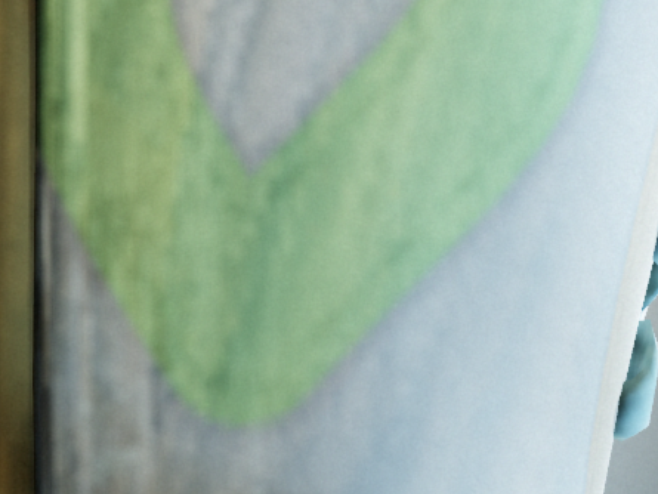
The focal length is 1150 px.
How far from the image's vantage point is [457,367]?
0.062 m

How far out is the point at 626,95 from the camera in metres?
0.072

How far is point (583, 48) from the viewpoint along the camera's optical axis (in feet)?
0.226

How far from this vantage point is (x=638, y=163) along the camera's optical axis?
7.3 cm

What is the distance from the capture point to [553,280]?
0.067m

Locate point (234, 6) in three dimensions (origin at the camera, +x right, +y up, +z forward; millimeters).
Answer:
(-5, 13, 60)

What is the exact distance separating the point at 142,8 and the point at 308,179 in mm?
13

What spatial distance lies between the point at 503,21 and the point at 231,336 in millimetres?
24

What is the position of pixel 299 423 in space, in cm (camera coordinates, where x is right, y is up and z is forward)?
(-0.1, -0.9, 5.7)

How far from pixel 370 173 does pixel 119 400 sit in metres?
0.017

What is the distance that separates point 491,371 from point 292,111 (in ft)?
0.059

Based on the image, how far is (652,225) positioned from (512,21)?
20 mm

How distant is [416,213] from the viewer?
0.061 metres

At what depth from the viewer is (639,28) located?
7.2 cm

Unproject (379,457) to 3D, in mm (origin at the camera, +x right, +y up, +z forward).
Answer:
(3, -11, 59)

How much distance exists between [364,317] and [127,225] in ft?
0.043

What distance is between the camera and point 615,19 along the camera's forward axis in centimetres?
7.1

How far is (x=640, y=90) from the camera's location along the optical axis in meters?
0.073
